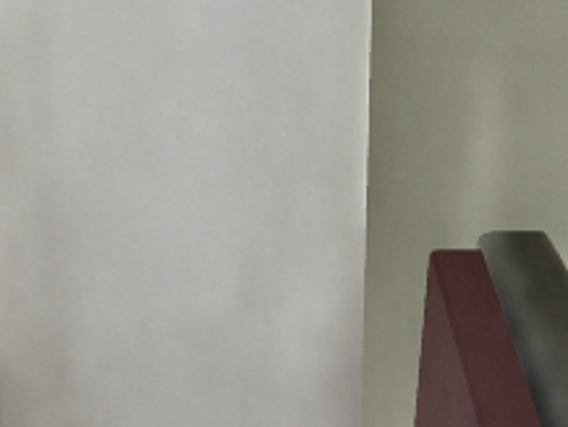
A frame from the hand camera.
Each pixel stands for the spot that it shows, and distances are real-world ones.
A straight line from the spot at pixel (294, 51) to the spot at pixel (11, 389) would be 2.6 centimeters long.
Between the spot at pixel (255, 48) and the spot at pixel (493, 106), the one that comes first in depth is the spot at pixel (255, 48).
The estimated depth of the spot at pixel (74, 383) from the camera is 8.8 centimeters.
